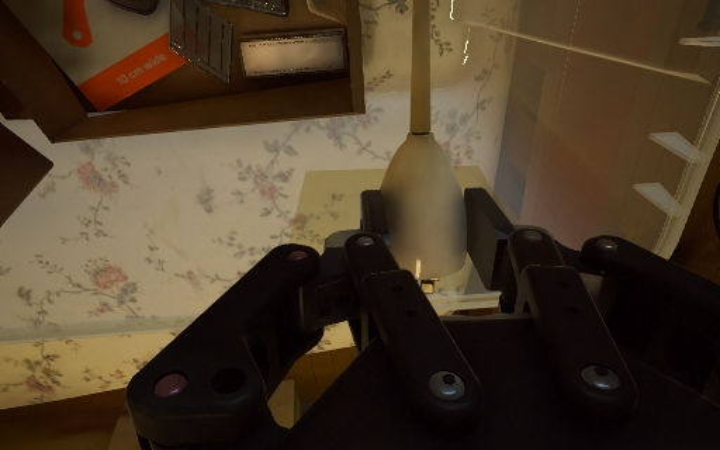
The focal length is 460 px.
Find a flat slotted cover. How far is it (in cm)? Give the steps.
Location: (197, 20)
Endpoints: (168, 42), (233, 42)
Size in the image = 233 − 168 = 65 px
True size ≈ 4.9 cm
Depth = focal length × true size / size in the image = 460 × 4.9 / 65 = 34.7 cm
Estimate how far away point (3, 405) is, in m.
0.628
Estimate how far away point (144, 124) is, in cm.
37.3
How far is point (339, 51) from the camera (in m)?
0.400
